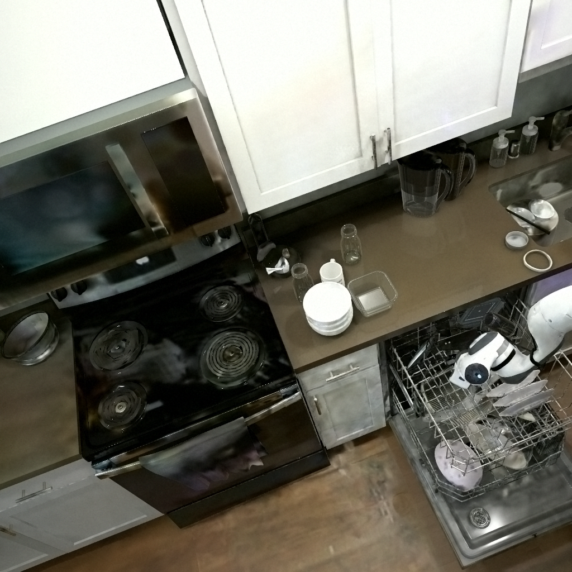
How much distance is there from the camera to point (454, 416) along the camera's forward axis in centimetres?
191.6

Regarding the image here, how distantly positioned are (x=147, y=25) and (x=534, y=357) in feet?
4.433

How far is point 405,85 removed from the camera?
4.879 feet

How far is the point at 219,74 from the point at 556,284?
1432mm

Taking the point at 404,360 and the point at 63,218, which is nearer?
the point at 63,218

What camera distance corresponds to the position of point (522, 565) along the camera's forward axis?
6.893 ft

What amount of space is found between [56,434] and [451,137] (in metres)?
1.651

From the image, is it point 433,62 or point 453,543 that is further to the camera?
point 453,543

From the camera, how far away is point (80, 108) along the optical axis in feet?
4.152

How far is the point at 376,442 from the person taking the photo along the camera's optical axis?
251.1cm

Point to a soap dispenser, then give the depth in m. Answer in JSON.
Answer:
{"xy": [496, 152], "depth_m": 2.124}

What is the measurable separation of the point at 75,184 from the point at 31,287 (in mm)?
386

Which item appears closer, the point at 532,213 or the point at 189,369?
the point at 189,369

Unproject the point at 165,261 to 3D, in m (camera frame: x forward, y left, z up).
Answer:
(1.963, 0.452, 0.093)

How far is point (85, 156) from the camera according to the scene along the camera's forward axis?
1.258 meters

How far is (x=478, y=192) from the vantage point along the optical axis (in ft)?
6.954

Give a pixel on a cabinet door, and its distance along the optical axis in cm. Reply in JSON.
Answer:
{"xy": [358, 406], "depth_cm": 220.1}

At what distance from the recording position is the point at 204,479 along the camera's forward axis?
1.997 meters

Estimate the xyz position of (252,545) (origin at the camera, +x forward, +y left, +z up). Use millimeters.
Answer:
(2338, 148, -1154)

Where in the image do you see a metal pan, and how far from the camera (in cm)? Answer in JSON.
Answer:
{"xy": [31, 338], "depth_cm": 207.8}
